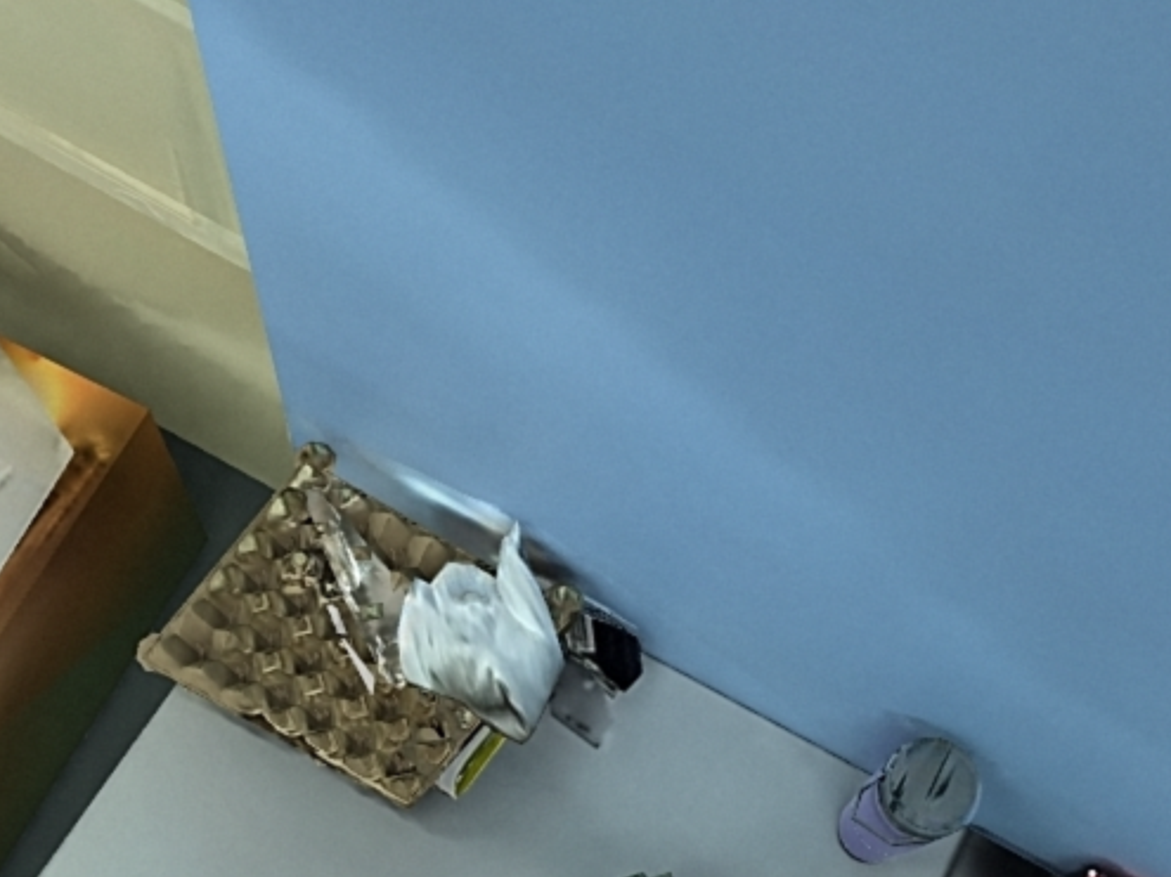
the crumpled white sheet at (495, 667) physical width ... 0.16 meters
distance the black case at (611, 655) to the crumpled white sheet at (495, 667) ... 0.20 meters
